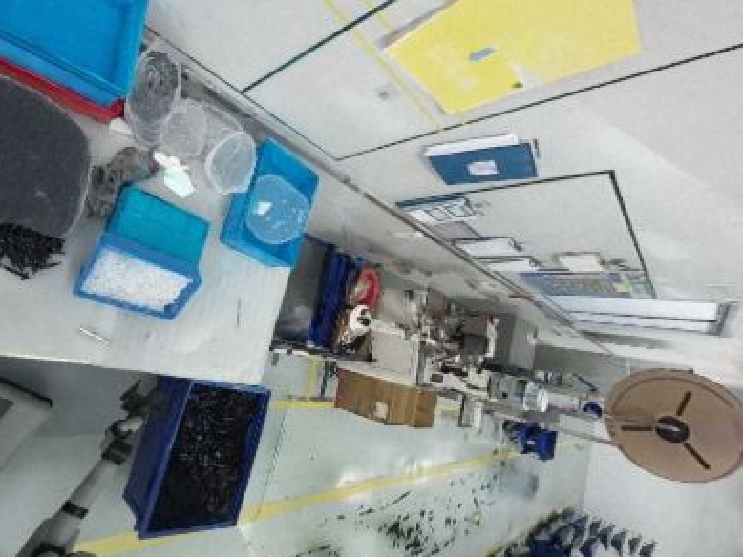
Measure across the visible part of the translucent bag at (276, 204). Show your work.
Actual span ≈ 20.0 cm
Endpoints: (252, 230), (293, 188)
Span in pixels = √((293 − 252)² + (230 − 188)²) = 59 px
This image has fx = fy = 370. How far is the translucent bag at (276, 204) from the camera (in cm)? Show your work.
Depth = focal length × actual span / span in pixels = 370 × 20.0 / 59 = 125.4 cm
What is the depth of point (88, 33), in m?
0.82
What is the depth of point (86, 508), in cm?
99.8
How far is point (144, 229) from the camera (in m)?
0.96
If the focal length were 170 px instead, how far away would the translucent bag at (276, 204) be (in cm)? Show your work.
Depth = focal length × actual span / span in pixels = 170 × 20.0 / 59 = 57.6 cm
